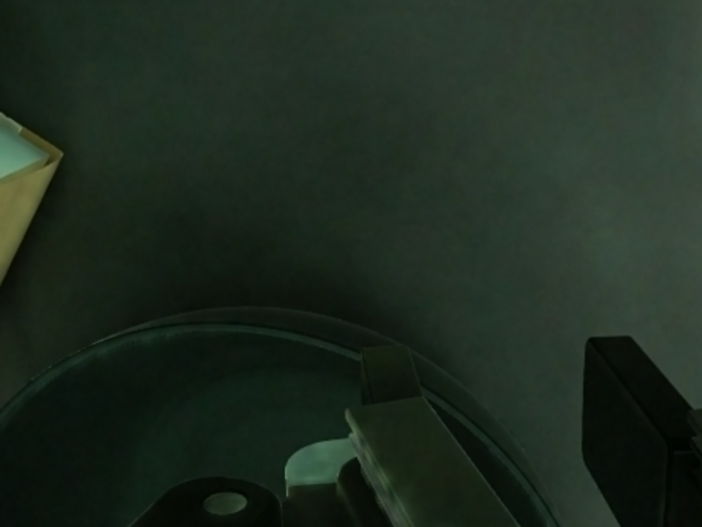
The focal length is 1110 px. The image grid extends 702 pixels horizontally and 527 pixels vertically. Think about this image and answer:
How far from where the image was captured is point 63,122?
0.319 meters

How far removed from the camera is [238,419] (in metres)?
0.334

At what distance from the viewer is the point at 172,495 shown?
121 mm

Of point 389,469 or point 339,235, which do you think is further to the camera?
point 339,235

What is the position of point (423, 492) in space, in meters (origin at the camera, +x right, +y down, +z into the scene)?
(0.007, 0.022, 0.107)

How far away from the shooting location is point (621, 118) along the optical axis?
288 mm

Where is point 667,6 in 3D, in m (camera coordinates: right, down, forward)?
(0.078, -0.064, 0.278)

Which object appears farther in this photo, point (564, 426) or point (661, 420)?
point (564, 426)

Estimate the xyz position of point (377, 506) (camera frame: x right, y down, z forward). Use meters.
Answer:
(0.003, 0.026, 0.120)

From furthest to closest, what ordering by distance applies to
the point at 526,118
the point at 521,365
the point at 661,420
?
the point at 521,365
the point at 526,118
the point at 661,420

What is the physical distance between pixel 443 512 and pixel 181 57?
0.739ft

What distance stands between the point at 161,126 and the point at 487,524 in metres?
0.232

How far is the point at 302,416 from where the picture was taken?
330mm

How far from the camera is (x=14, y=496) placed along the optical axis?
31.3 centimetres

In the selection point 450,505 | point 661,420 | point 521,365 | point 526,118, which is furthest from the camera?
point 521,365

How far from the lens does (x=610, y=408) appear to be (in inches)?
6.32

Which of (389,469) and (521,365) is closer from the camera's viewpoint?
(389,469)

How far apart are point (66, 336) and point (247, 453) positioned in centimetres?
6.7

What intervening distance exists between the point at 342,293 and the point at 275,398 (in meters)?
0.039

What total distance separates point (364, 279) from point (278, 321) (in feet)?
0.193

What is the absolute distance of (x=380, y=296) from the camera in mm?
316

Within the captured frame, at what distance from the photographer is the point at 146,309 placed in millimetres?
332

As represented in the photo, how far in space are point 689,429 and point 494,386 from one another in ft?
0.584
